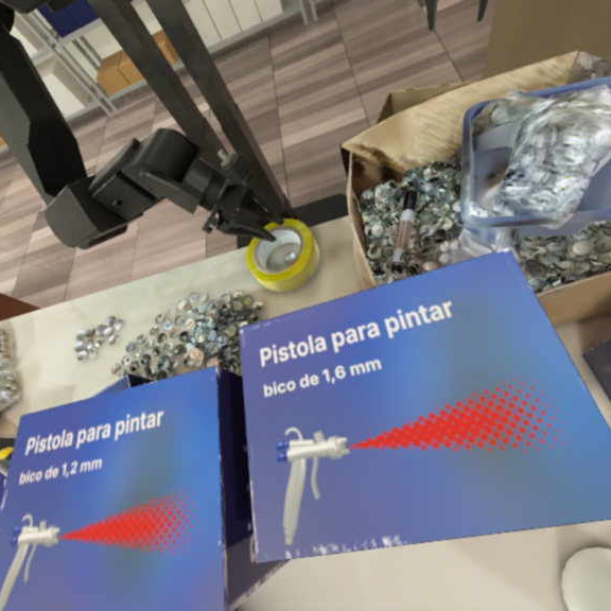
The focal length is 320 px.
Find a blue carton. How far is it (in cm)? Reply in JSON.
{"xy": [414, 367], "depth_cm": 17.0}
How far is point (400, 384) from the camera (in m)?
0.169
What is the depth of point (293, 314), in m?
0.206
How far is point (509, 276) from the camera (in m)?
0.173
